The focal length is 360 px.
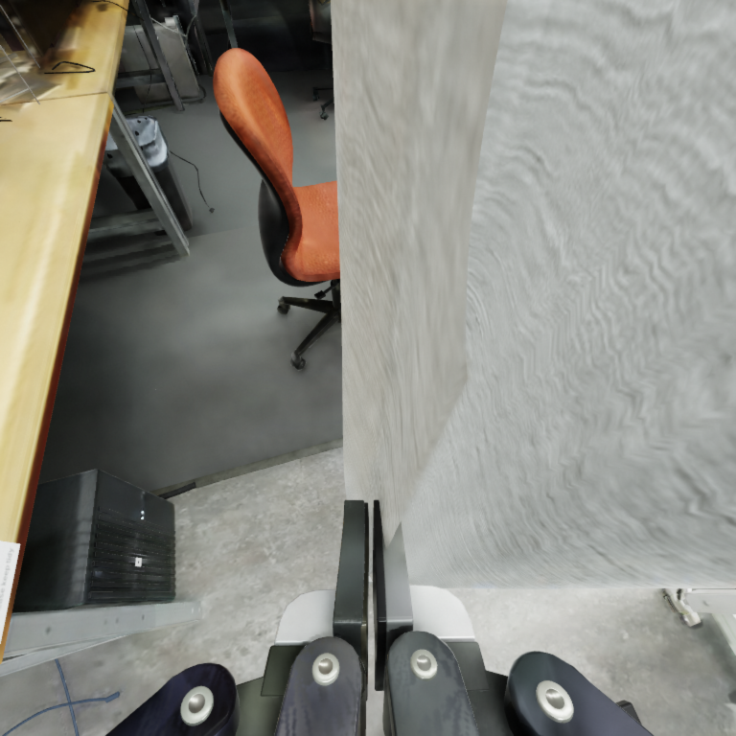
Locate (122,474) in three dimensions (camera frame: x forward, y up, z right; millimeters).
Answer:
(1365, -410, -943)

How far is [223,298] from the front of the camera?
184.7 cm

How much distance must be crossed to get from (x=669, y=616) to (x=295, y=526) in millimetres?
1233

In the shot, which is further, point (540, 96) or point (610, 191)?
point (540, 96)

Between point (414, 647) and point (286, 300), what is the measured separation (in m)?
1.72

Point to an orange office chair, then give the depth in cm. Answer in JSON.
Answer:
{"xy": [307, 235], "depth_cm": 126.9}

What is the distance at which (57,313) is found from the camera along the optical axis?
0.80 m

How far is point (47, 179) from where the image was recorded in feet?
3.57

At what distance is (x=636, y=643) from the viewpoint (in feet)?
3.55

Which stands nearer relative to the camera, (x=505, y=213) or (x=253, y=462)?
(x=505, y=213)

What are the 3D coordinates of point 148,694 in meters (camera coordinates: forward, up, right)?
(1.028, -0.943, -0.636)

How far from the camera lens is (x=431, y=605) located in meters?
0.07

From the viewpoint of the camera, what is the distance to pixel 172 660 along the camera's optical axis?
3.504ft

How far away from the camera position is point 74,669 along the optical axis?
1059 mm

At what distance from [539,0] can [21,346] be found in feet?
3.36

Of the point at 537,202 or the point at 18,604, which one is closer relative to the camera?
the point at 537,202

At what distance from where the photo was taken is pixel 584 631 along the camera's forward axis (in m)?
1.10

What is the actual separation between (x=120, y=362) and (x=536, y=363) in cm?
194.4
